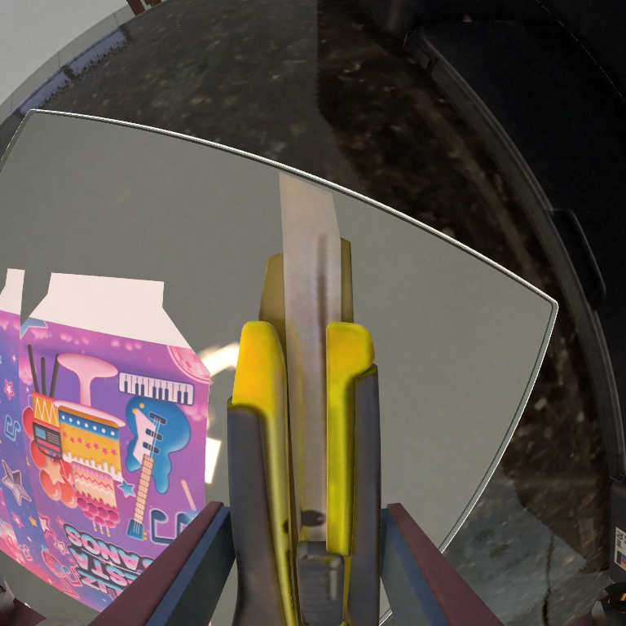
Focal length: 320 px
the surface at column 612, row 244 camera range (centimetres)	8.9
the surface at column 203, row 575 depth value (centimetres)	5.0
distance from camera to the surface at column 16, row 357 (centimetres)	10.2
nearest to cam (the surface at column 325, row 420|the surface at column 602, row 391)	surface at column 325, row 420
